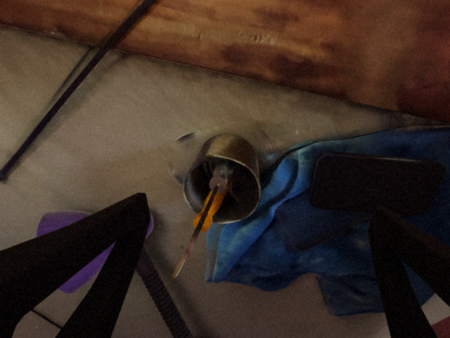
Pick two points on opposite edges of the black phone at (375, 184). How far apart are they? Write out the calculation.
Actual size ≈ 15.8 cm
Opposite edges: (311, 178), (438, 190)
Apparent size = √((438 - 311)² + (190 - 178)²) = 128 px
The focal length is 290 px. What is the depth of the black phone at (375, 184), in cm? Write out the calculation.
Depth = focal length × actual size / apparent size = 290 × 15.8 / 128 = 35.8 cm
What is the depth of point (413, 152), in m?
0.365
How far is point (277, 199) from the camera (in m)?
0.351
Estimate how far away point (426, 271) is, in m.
0.078
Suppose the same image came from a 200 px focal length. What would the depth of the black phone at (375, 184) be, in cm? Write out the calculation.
Depth = focal length × actual size / apparent size = 200 × 15.8 / 128 = 24.7 cm
